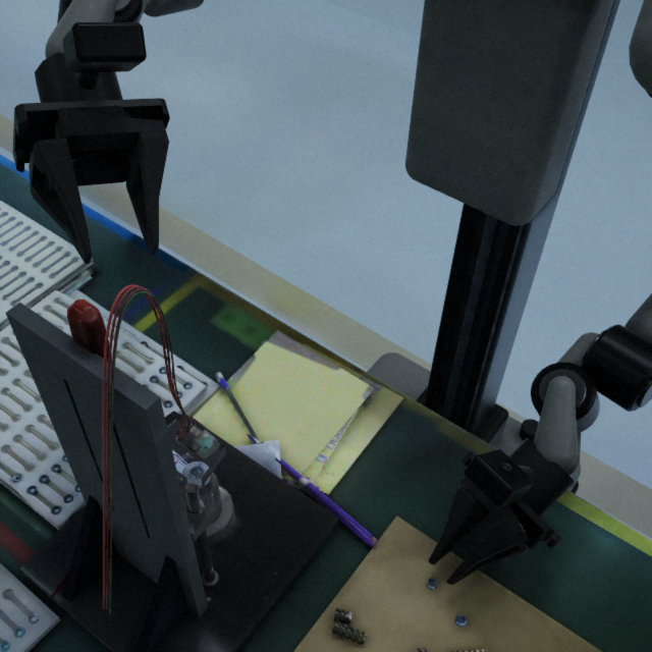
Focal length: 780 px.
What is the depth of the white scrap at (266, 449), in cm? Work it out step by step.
Real span ≈ 2.8 cm
Edges: (257, 463), (273, 440)
Span in pixels = √((273 − 257)² + (463 − 440)²) = 28 px
Depth = focal length × real span ÷ span in pixels = 780 × 2.8 ÷ 28 = 78.0 cm
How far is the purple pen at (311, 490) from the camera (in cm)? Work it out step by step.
Real span ≈ 15.1 cm
Edges: (264, 449), (375, 544)
Span in pixels = √((375 − 264)² + (544 − 449)²) = 146 px
Depth = focal length × real span ÷ span in pixels = 780 × 15.1 ÷ 146 = 80.7 cm
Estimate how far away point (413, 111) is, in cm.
87.6
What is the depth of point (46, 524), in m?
0.77
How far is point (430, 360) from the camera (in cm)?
192.9
